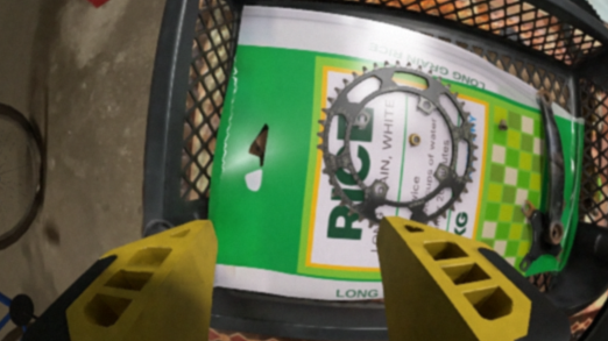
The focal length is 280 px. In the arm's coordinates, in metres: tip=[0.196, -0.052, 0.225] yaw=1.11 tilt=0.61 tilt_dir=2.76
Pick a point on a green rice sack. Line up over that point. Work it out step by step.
Green rice sack: pixel (281, 247)
Going straight down, the gripper lands at: (305, 189)
Error right in the picture ≈ -0.024 m
Error up in the picture ≈ -0.055 m
Picture right, in the arm's axes = (cos(yaw), sin(yaw)) = (cos(1.11), sin(1.11)) = (0.445, 0.896)
Picture up, in the arm's axes = (-sin(yaw), cos(yaw)) = (-0.896, 0.445)
Move = error right * picture right + error up * picture up = -0.024 * (0.445, 0.896) + (-0.055) * (-0.896, 0.445) = (0.039, -0.046) m
New position = tip + move = (0.196, -0.052) + (0.039, -0.046) = (0.235, -0.098) m
Length of the move = sqrt(0.039^2 + (-0.046)^2) = 0.060 m
Lined up before the move (within 0.02 m)? 0.060 >= 0.02, so no
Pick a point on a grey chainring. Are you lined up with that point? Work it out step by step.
Grey chainring: pixel (344, 160)
Going straight down, the gripper lands at: (305, 189)
Error right in the picture ≈ 0.037 m
Error up in the picture ≈ 0.026 m
Picture right, in the arm's axes = (cos(yaw), sin(yaw)) = (cos(1.11), sin(1.11)) = (0.445, 0.896)
Picture up, in the arm's axes = (-sin(yaw), cos(yaw)) = (-0.896, 0.445)
Move = error right * picture right + error up * picture up = 0.037 * (0.445, 0.896) + 0.026 * (-0.896, 0.445) = (-0.007, 0.045) m
New position = tip + move = (0.196, -0.052) + (-0.007, 0.045) = (0.189, -0.007) m
Length of the move = sqrt((-0.007)^2 + 0.045^2) = 0.046 m
Lined up (within 0.02 m)? 0.046 >= 0.02, so no
